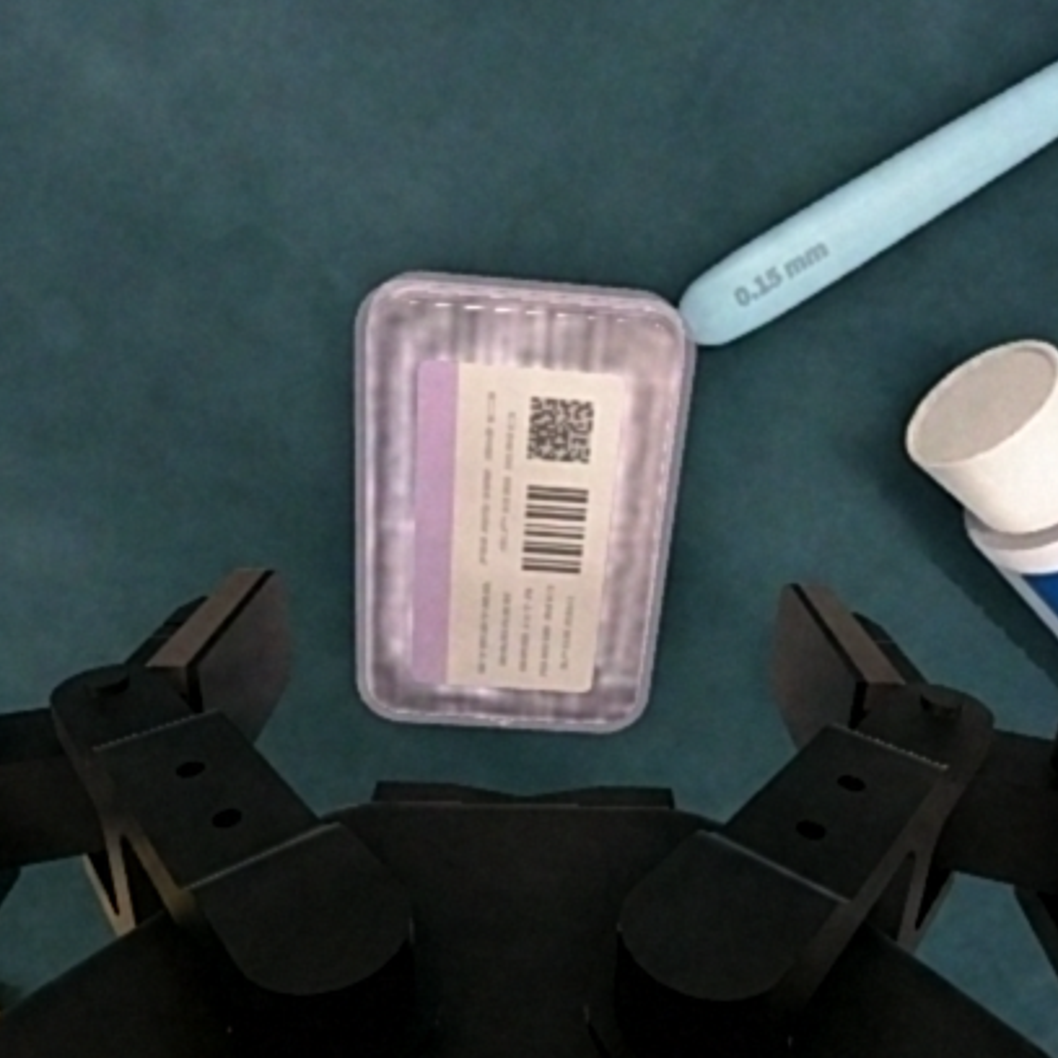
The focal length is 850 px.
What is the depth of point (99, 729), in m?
0.092
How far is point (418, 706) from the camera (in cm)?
18.6
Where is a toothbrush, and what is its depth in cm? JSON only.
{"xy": [965, 169], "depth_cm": 16.4}
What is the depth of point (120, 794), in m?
0.074
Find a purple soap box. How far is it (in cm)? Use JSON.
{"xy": [540, 475], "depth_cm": 16.7}
